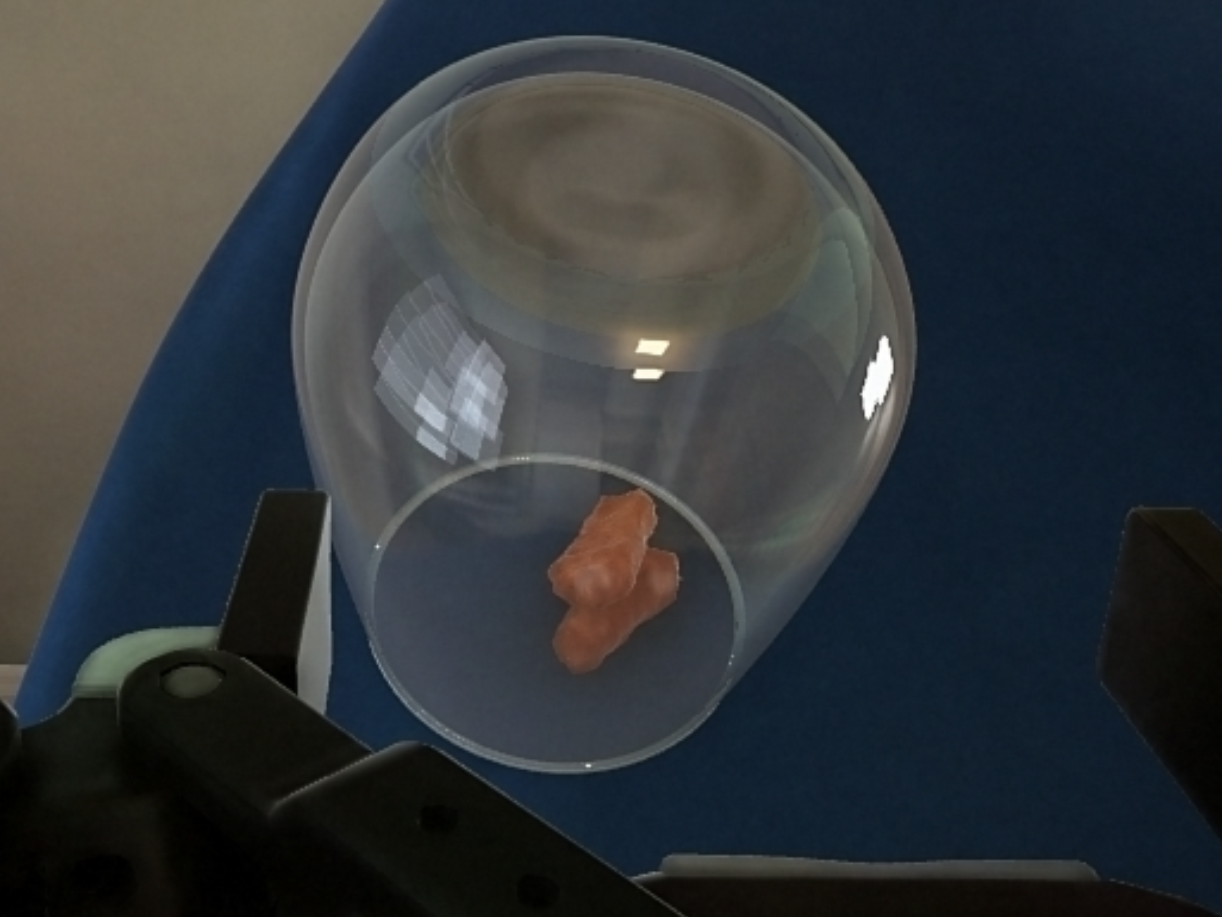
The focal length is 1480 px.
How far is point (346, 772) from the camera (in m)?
0.098
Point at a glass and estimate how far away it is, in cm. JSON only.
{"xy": [539, 337], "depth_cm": 17.6}
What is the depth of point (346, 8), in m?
0.746
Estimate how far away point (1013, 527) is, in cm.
29.0
